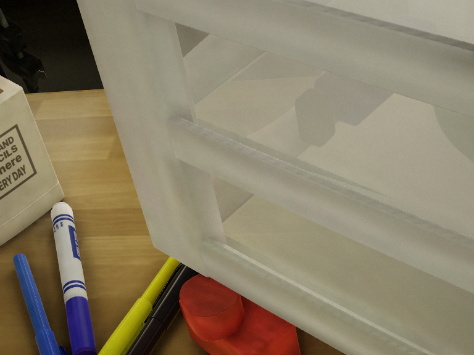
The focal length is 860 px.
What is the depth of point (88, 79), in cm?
217.3
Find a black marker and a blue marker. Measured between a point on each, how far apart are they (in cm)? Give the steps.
Black marker: at (144, 341), depth ≈ 47.8 cm
Blue marker: at (32, 289), depth ≈ 52.7 cm
Gap across the image ≈ 7.7 cm
Depth gap = 52.7 − 47.8 = 4.9 cm
Straight-line distance = √(gap across the image² + depth gap²) = √(7.7² + 4.9²) = 9.1 cm
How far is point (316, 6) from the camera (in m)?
0.281
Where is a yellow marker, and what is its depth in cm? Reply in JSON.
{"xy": [160, 277], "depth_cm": 51.7}
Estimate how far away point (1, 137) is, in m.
0.545
